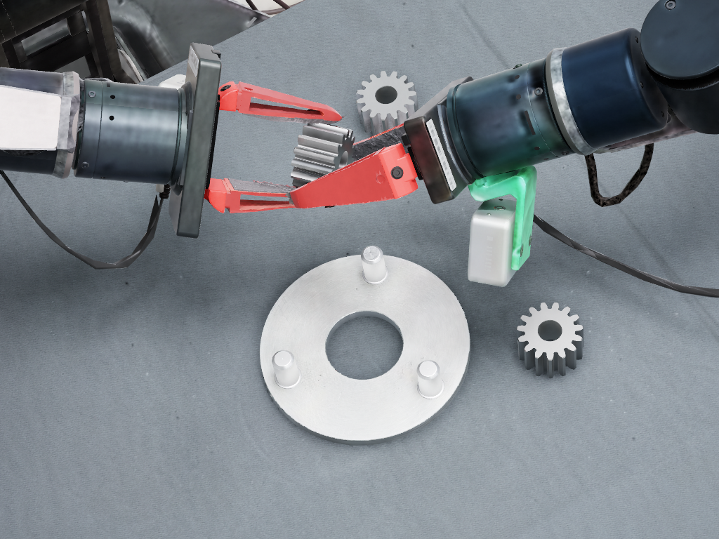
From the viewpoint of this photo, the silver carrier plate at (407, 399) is 116.8 cm away.
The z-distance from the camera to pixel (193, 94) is 106.2 cm.
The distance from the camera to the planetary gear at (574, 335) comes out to 115.9 cm.
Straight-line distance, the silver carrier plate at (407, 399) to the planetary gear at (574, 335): 11.3 cm.
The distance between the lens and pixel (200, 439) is 117.8 cm.
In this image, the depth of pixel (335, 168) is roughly 108.8 cm.
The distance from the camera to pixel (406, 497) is 114.3 cm.
